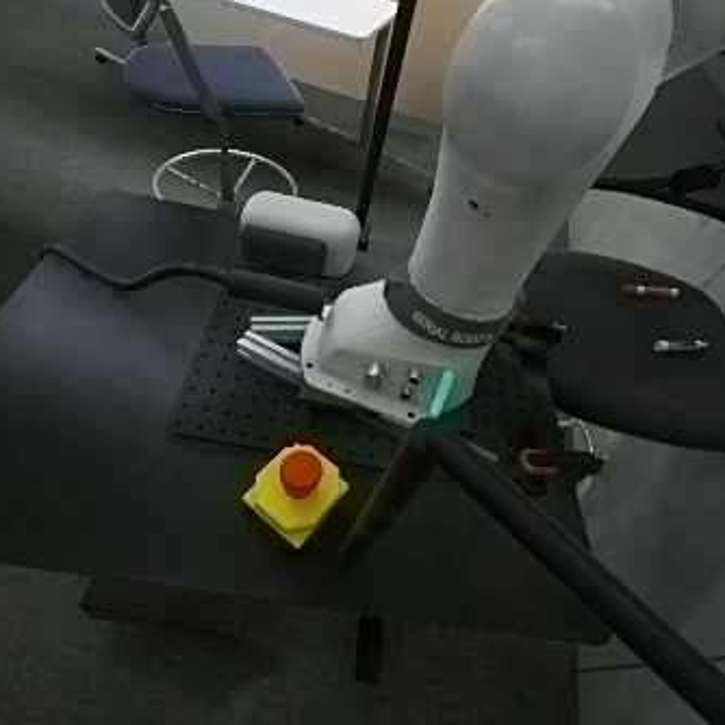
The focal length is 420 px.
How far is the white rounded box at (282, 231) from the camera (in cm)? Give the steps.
Physical span ~ 17.2 cm
Edge pixels: (241, 223), (355, 247)
Span in the image = sqrt((355 - 241)**2 + (247 - 223)**2) = 116 px
Distance from the camera = focal length * physical span / span in the image = 420 * 17.2 / 116 = 62.3 cm
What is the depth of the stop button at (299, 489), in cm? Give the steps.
Physical span ~ 9.1 cm
Edge pixels: (264, 531), (326, 458)
Span in the image = sqrt((326 - 264)**2 + (531 - 458)**2) = 96 px
Distance from the camera = focal length * physical span / span in the image = 420 * 9.1 / 96 = 39.8 cm
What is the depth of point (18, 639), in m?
1.005
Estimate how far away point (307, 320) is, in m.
0.566
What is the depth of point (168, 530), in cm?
41.7
